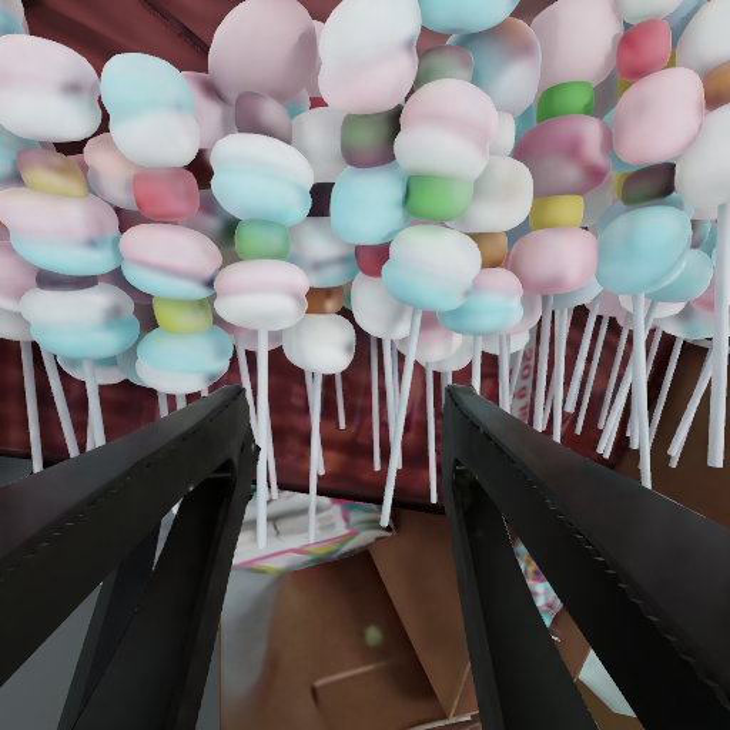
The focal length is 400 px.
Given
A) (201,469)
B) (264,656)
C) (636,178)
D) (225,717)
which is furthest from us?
(264,656)

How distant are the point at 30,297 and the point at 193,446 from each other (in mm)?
111

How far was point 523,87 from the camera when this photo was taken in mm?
117

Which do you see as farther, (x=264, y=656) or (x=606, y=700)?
(x=606, y=700)

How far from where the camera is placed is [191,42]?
0.518 ft

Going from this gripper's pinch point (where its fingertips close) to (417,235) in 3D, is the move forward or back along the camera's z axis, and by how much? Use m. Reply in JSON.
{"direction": "forward", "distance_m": 0.036}

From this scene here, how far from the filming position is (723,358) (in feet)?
0.380

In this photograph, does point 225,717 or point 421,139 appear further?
point 225,717

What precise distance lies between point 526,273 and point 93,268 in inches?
5.56

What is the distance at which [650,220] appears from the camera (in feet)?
0.414

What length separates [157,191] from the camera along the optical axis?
0.116 metres

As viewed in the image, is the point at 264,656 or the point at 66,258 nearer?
the point at 66,258

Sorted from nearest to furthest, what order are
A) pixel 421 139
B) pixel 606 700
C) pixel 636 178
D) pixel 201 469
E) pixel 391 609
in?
pixel 201 469 < pixel 421 139 < pixel 636 178 < pixel 391 609 < pixel 606 700

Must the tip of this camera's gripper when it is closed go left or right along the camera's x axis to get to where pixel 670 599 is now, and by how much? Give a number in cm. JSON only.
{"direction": "right", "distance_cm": 2.2}

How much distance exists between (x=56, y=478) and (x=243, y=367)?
5.31 inches

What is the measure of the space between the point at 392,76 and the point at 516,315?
0.080m

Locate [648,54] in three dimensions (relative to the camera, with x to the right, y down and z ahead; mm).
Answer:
(81, -89, 116)

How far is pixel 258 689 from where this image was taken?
75.4cm

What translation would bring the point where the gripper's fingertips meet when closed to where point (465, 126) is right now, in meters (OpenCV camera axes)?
(0.029, -0.070, 0.024)

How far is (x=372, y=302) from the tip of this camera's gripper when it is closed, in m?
0.069

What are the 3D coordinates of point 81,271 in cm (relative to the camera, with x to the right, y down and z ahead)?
(-8.6, -2.8, 12.3)

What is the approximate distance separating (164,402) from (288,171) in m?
0.116

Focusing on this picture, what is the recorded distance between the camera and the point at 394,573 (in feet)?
2.998

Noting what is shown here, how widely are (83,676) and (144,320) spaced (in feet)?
1.523

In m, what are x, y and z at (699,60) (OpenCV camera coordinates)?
(0.101, -0.092, 0.122)

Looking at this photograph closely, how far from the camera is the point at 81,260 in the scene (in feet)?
0.396

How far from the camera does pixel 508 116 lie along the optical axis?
0.124 meters
